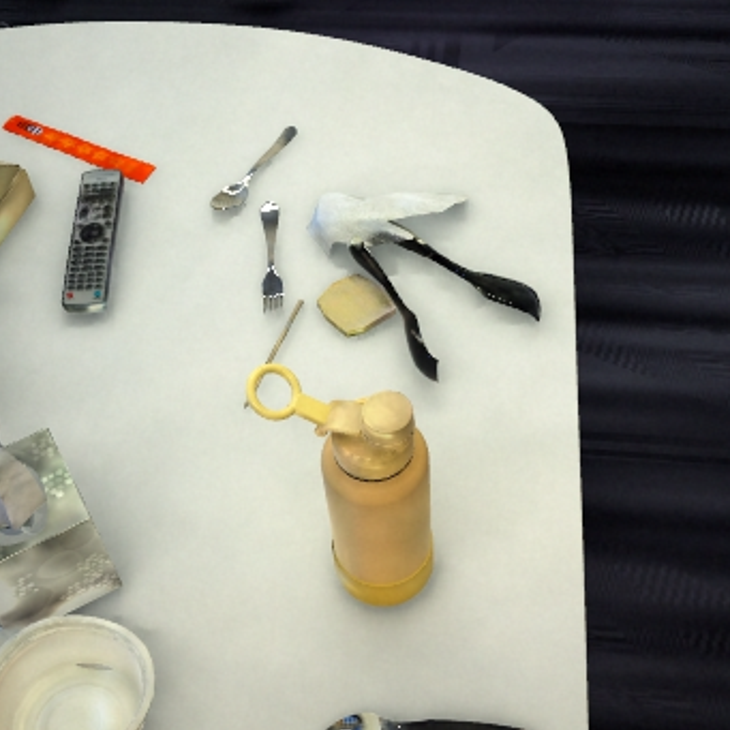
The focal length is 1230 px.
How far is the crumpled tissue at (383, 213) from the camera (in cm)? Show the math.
True size ≈ 18.9 cm
Opposite edges: (304, 227), (468, 199)
Size in pixels = √((468 − 304)² + (227 − 199)²) = 166 px
Depth = focal length × true size / size in pixels = 1230 × 18.9 / 166 = 140.0 cm
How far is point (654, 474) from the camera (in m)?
2.049
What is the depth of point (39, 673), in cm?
107.5
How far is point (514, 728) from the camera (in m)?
1.033
